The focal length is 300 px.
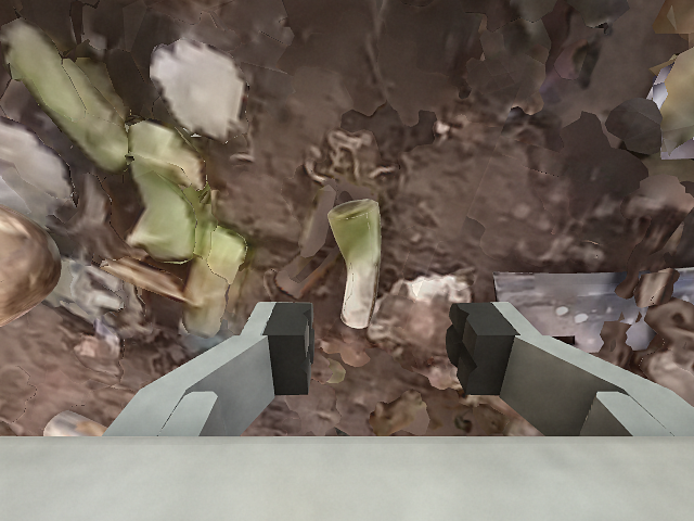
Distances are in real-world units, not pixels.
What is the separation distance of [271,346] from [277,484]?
0.131 feet

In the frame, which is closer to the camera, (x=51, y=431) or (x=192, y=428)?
(x=192, y=428)

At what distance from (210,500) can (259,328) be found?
1.65 inches

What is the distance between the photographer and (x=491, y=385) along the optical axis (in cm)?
7.2

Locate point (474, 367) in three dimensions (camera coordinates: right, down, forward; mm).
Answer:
(30, 25, 71)

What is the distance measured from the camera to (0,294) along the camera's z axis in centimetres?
10.2

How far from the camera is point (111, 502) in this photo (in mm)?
28

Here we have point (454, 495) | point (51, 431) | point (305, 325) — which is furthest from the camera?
point (51, 431)

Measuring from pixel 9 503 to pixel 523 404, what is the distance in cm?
8.2

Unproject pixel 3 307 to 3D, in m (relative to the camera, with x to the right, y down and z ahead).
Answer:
(-0.120, 0.017, 0.105)

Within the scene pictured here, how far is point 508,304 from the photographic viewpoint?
78mm

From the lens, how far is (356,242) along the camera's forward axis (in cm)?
11.5

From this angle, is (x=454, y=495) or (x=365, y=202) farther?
(x=365, y=202)

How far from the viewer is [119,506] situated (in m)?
0.027

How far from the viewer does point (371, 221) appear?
4.46 inches

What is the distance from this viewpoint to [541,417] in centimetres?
6.4

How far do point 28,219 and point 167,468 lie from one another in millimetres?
139
